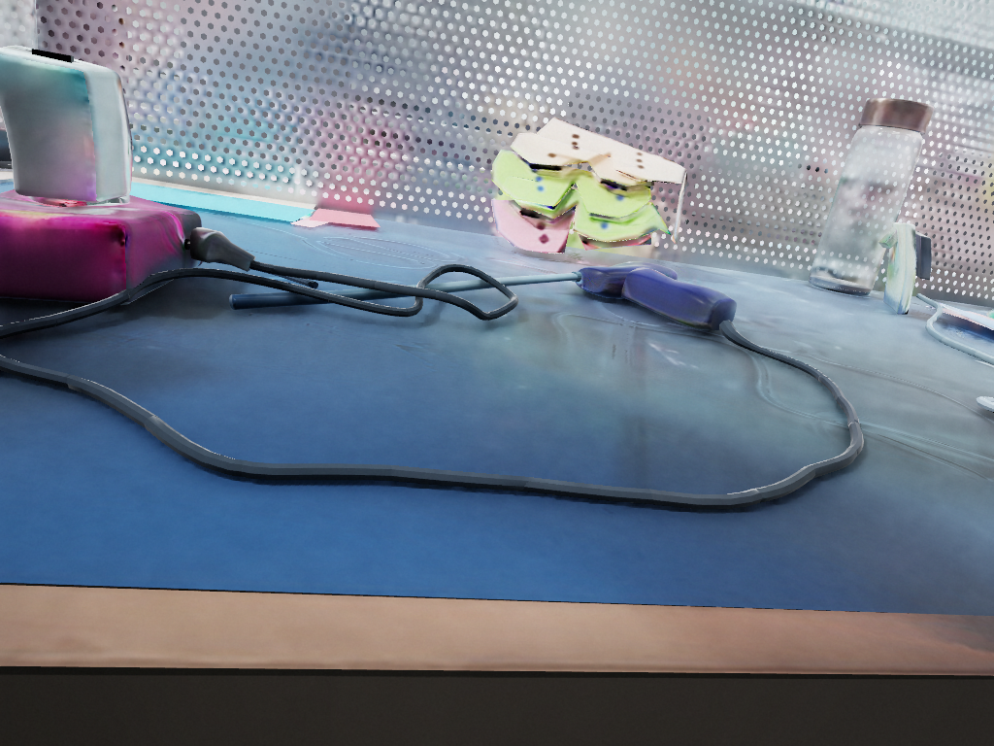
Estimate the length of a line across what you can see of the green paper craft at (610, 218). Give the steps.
Real size ≈ 13.7 cm
Opposite edges: (515, 200), (668, 229)
Size in pixels = sqrt((668 - 515)^2 + (229 - 200)^2) = 156 px
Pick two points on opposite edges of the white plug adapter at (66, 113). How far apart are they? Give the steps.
Real size ≈ 5.4 cm
Opposite edges: (66, 55), (66, 200)
Size in pixels = 200 - 55 = 145 px
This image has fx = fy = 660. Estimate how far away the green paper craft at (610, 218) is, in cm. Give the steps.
Depth = focal length * real size / size in pixels = 660 * 13.7 / 156 = 58.0 cm
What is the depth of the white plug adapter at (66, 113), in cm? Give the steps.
Depth = focal length * real size / size in pixels = 660 * 5.4 / 145 = 24.6 cm
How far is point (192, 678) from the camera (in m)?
0.107
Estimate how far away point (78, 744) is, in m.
0.108
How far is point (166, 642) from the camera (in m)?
0.108
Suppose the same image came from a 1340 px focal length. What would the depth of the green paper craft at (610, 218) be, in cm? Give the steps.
Depth = focal length * real size / size in pixels = 1340 * 13.7 / 156 = 117.7 cm
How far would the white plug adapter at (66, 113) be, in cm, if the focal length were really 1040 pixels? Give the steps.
Depth = focal length * real size / size in pixels = 1040 * 5.4 / 145 = 38.7 cm
